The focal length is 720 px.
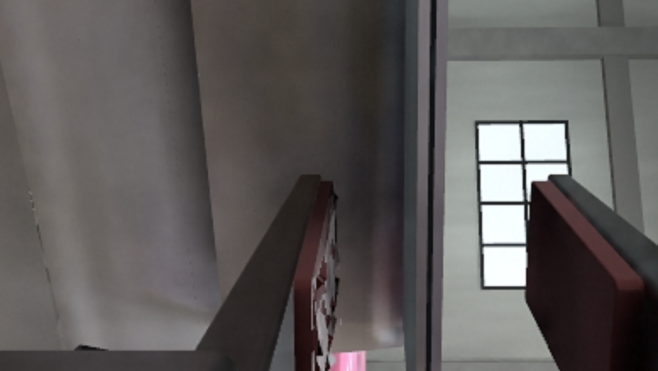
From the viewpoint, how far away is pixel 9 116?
5.39 inches

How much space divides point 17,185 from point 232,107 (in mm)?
48

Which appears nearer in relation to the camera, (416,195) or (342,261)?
(416,195)

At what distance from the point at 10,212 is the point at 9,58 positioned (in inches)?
1.24

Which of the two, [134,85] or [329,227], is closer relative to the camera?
[329,227]

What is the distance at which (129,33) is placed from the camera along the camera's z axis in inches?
5.15

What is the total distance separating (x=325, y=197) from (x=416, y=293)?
23 mm

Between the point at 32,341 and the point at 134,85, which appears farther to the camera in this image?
the point at 32,341

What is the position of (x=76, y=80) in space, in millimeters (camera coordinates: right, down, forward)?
(-46, -19, 134)

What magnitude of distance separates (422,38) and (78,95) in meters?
0.08

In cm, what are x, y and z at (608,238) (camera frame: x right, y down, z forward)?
(3.4, 0.6, 8.7)

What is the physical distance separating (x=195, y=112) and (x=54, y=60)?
2.6cm

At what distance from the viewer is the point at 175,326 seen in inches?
6.22

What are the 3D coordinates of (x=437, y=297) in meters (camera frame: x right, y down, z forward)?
(0.014, 0.014, 0.092)

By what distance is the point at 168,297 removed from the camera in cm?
15.5

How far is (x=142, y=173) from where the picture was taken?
0.468 ft

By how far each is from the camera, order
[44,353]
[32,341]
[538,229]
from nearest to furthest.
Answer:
[44,353]
[538,229]
[32,341]

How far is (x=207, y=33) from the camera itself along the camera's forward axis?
121 millimetres

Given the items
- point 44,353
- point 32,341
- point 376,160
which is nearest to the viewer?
point 44,353

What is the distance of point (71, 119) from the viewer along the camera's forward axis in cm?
13.7

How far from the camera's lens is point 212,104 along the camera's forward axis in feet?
0.41

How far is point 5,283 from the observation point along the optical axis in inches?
5.95

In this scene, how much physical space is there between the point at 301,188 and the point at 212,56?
0.03 metres
